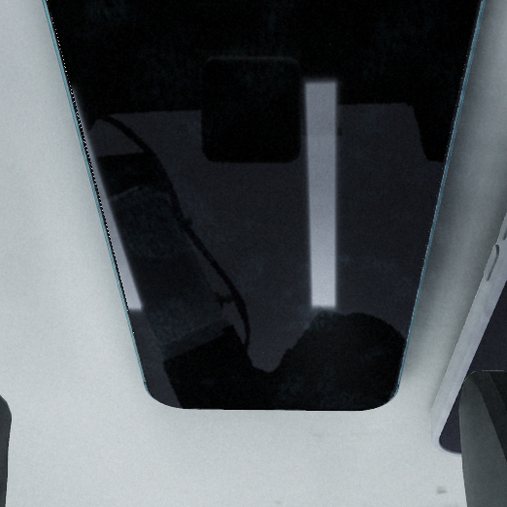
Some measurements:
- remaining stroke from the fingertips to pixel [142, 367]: 5 cm
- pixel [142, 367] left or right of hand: left
